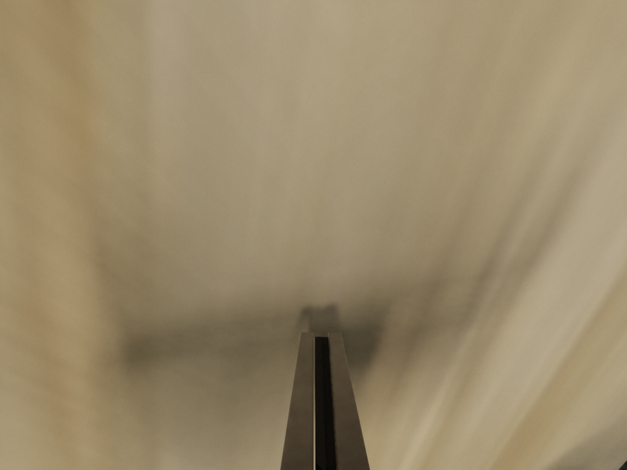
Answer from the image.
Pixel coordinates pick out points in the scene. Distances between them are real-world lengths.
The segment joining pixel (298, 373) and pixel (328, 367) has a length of 0.9 centimeters.
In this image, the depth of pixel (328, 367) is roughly 9.1 centimeters.
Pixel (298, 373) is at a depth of 8.8 centimeters.
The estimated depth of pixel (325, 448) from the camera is 7.0 centimeters.
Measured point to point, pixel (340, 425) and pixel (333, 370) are 1.6 centimeters apart.
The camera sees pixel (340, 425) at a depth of 7.4 centimeters.
